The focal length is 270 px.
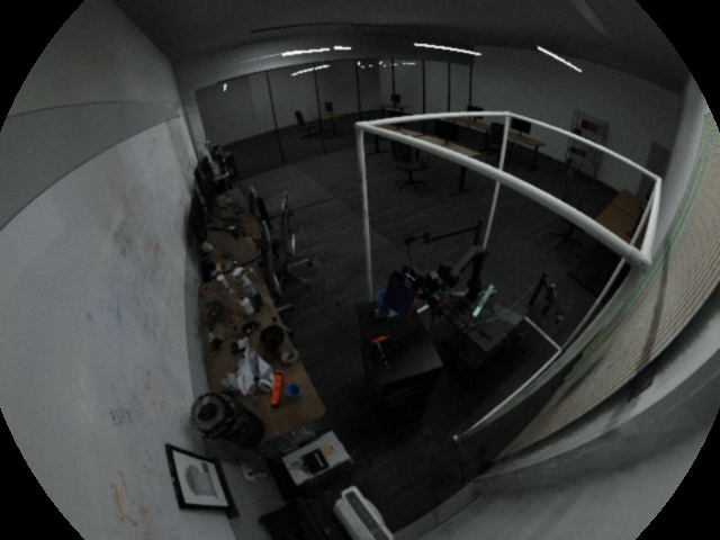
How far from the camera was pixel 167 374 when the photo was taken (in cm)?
97.0

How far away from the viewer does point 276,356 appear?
1468 millimetres

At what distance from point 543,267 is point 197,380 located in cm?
250.0

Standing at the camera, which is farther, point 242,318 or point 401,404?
point 242,318

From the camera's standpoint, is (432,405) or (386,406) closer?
(386,406)

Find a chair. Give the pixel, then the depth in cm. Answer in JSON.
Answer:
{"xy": [285, 235], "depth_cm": 258.7}

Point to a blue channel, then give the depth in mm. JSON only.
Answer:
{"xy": [394, 300], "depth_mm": 1052}

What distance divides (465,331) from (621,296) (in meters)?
1.008

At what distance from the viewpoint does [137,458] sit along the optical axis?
0.468 m

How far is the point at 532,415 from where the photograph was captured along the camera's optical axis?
1644 mm

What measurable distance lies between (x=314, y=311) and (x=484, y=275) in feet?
5.705

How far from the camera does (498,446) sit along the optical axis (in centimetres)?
152.9

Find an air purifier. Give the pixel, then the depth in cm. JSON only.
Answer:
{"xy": [361, 518], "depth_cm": 98.7}

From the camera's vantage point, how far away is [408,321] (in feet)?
4.494

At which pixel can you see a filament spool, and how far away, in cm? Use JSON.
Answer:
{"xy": [196, 419], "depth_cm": 84.5}

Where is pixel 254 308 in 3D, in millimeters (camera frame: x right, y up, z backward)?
(-777, -287, -1845)

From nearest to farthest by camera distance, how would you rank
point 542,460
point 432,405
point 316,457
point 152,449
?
point 152,449, point 542,460, point 316,457, point 432,405

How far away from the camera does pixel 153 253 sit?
1.356 meters

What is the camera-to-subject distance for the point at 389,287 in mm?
1020

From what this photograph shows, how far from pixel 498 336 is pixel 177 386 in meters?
1.724

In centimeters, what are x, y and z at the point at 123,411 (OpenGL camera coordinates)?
(-77.7, -46.3, -53.4)
